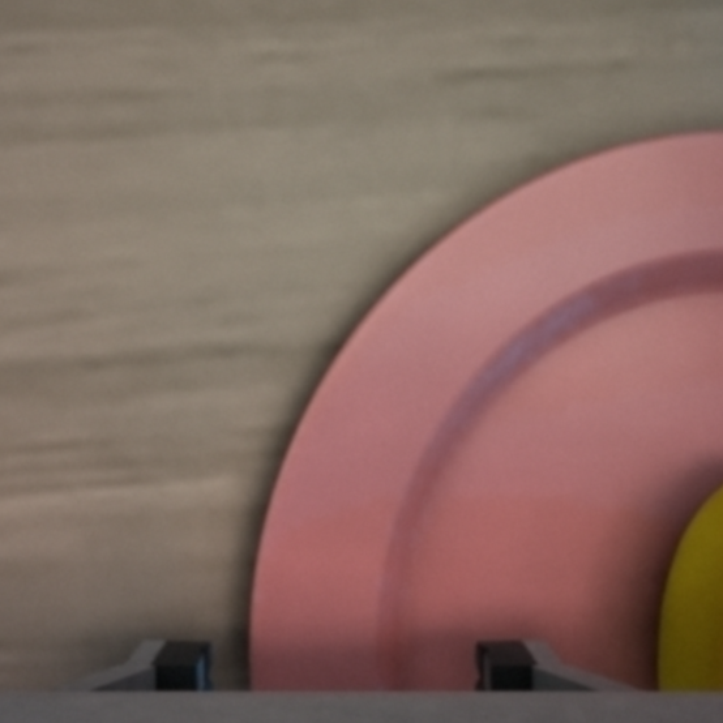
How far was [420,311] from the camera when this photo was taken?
172 mm

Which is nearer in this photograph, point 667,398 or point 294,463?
point 294,463

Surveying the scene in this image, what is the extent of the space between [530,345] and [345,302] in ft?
0.15

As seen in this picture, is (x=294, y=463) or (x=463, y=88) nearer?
(x=294, y=463)

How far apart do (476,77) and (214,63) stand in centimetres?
6.6

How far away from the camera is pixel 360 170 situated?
0.18 metres

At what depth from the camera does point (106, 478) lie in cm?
17.6

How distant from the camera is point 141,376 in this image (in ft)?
0.58

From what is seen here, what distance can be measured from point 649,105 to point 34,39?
15.4cm

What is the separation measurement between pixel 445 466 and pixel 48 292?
0.343ft

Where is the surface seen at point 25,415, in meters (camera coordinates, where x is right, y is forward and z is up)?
(-0.080, 0.173, -0.013)

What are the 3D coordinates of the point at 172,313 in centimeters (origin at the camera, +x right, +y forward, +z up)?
(-4.6, 17.8, 1.2)

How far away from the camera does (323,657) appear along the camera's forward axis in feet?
0.55

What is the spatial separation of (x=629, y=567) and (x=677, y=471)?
2.8 cm

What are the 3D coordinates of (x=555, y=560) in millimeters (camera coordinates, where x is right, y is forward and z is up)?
(49, 186, -51)

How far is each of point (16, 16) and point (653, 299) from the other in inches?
6.68

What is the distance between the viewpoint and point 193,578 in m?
0.18

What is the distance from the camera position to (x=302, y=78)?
183mm

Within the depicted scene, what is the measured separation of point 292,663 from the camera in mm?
168

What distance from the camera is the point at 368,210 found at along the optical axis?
0.18 meters
